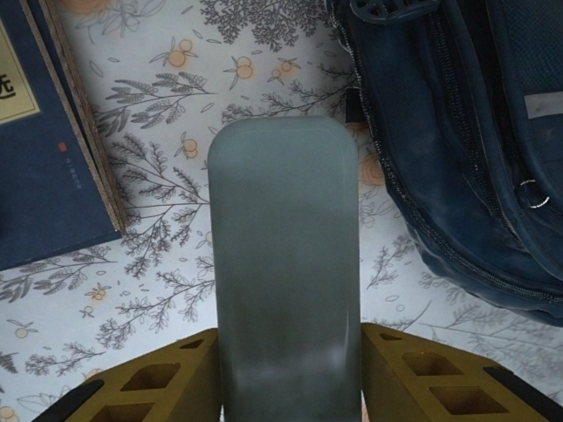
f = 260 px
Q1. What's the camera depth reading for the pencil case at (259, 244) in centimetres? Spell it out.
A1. seven centimetres

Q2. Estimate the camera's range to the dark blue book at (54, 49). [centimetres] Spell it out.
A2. sixteen centimetres

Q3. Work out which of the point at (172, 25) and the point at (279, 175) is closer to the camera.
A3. the point at (279, 175)

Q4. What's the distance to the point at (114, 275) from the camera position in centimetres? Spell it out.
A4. twenty centimetres

